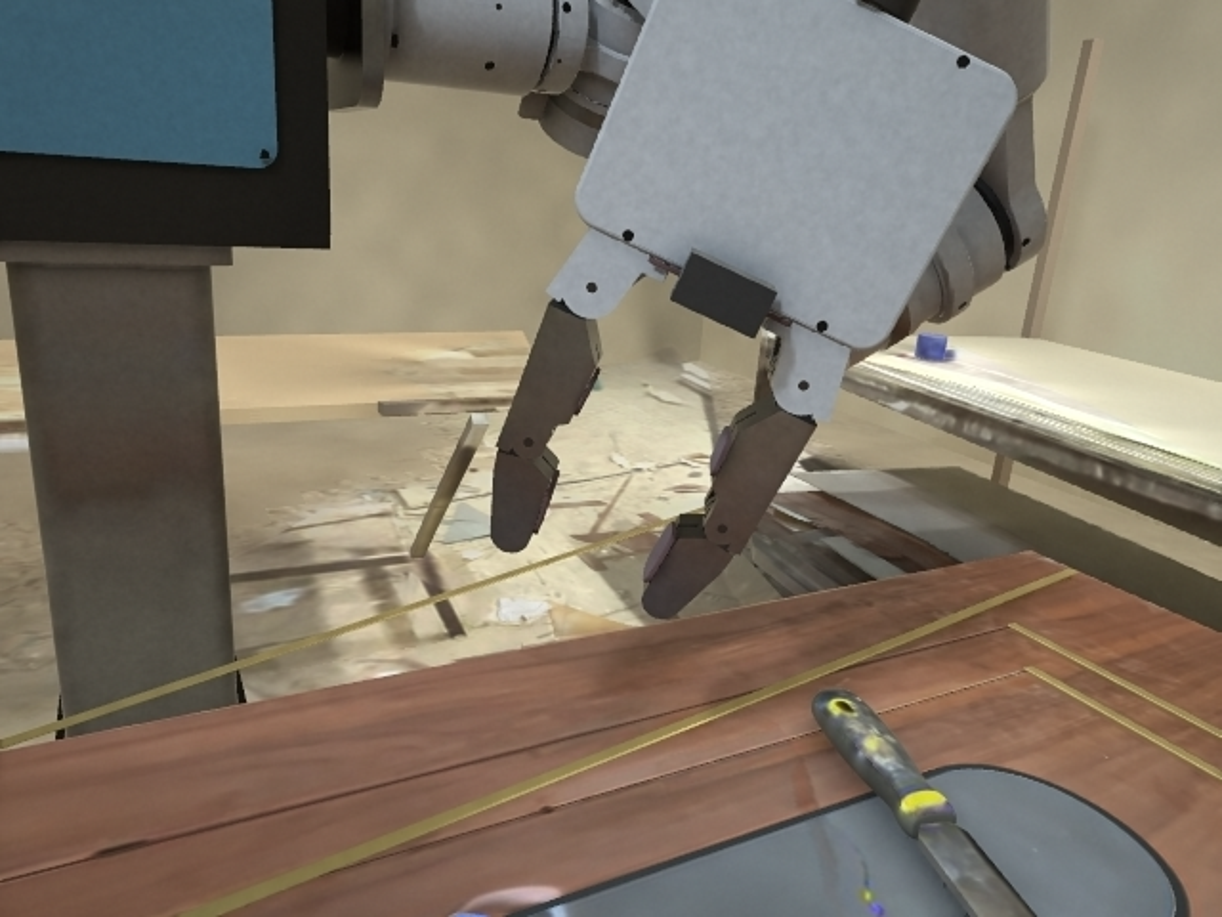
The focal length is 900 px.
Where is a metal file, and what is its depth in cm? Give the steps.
Pixel: (919, 816)
Endpoints: (899, 826), (939, 794)
Span in the image = √((939 - 899)² + (826 - 794)²) = 51 px
Actual span ≈ 2.7 cm
Depth = focal length × actual span / span in the image = 900 × 2.7 / 51 = 47.6 cm
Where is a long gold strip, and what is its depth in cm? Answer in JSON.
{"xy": [415, 828], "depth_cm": 45.2}
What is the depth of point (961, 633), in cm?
70.2
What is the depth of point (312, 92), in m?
0.618
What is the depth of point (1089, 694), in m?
0.625
